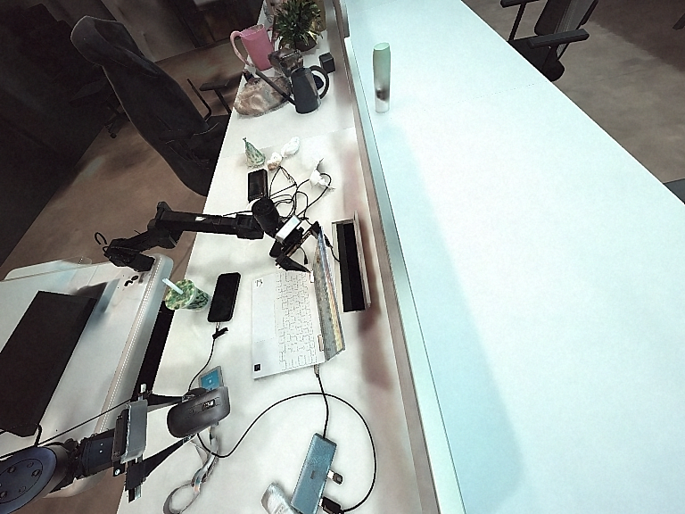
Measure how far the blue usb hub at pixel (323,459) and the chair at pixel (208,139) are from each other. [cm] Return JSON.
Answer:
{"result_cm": 202.8}
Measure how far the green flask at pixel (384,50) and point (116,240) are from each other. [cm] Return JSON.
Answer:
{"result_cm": 118.3}
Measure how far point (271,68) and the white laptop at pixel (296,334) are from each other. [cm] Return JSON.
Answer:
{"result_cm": 178.9}
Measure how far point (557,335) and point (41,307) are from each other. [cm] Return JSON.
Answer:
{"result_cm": 166.2}
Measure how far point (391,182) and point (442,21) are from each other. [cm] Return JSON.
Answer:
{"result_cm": 135.5}
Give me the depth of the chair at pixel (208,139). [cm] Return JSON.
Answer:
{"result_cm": 162.8}
